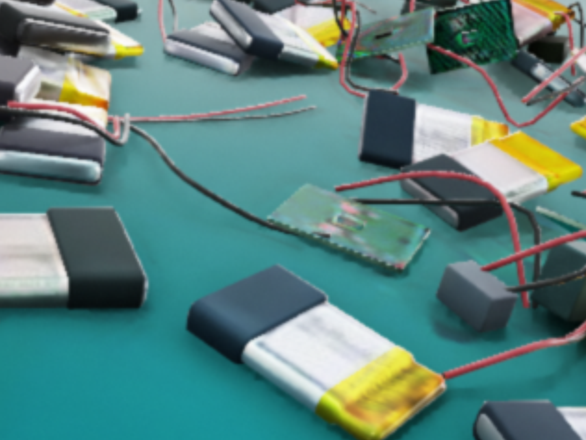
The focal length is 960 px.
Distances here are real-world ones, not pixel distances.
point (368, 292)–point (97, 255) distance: 4.4cm
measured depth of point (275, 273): 13.9cm
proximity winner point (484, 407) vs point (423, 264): point (484, 407)
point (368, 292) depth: 15.1cm
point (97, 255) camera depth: 13.1cm
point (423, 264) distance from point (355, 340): 3.7cm
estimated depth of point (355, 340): 13.1cm
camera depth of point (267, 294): 13.4cm
